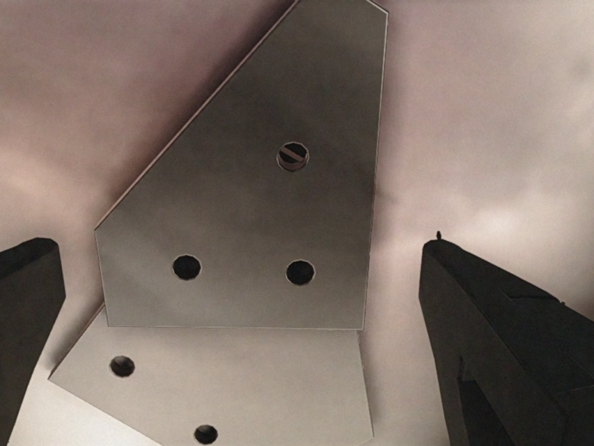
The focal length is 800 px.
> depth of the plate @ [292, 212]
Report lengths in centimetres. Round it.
14
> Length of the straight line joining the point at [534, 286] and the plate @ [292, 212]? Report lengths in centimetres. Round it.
4
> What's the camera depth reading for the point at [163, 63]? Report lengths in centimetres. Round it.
14
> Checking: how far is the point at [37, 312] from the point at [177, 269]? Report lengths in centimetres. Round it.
3
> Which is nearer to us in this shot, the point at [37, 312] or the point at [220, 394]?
point at [37, 312]
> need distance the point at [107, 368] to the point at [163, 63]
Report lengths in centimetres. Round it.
6
